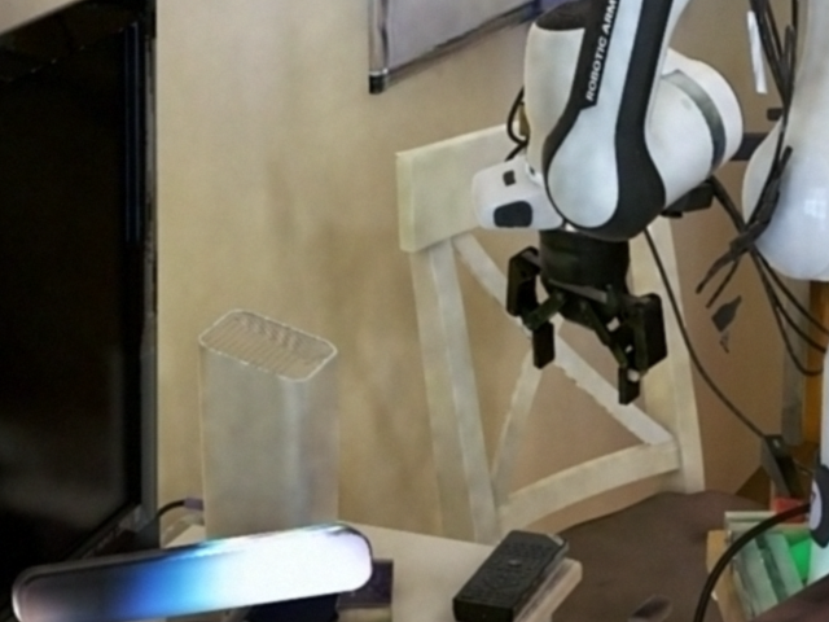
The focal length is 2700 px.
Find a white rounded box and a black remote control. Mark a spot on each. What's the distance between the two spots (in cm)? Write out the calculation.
White rounded box: pixel (292, 406), depth ≈ 231.7 cm
Black remote control: pixel (521, 555), depth ≈ 235.8 cm
Offset in the image plane ≈ 23.8 cm
Depth offset = 235.8 - 231.7 = 4.1 cm
Distance = sqrt(offset in the image plane^2 + depth offset^2) = sqrt(23.8^2 + 4.1^2) = 24.2 cm
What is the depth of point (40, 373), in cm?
202.7
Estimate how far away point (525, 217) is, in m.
2.142
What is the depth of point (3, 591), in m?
2.015
